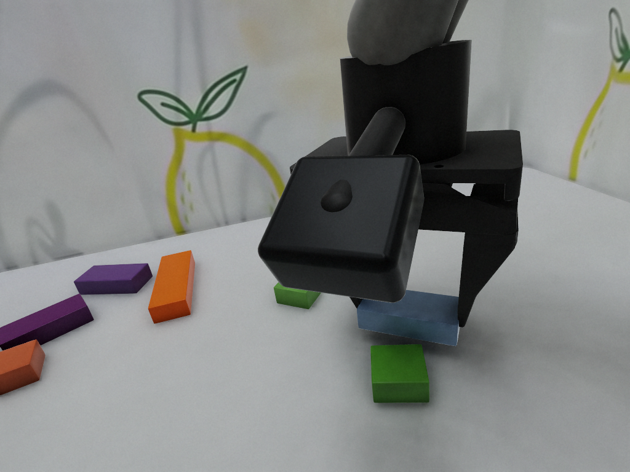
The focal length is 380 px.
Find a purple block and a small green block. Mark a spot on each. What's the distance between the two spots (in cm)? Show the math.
Purple block: pixel (138, 277), depth ≈ 33.8 cm
Small green block: pixel (390, 374), depth ≈ 19.8 cm
Gap across the image ≈ 19.8 cm
Depth gap = 33.8 − 19.8 = 14.0 cm
Straight-line distance = √(gap across the image² + depth gap²) = √(19.8² + 14.0²) = 24.2 cm
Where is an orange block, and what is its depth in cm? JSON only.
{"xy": [172, 270], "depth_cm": 33.3}
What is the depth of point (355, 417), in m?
0.196
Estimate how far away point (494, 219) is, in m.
0.156
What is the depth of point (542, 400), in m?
0.190
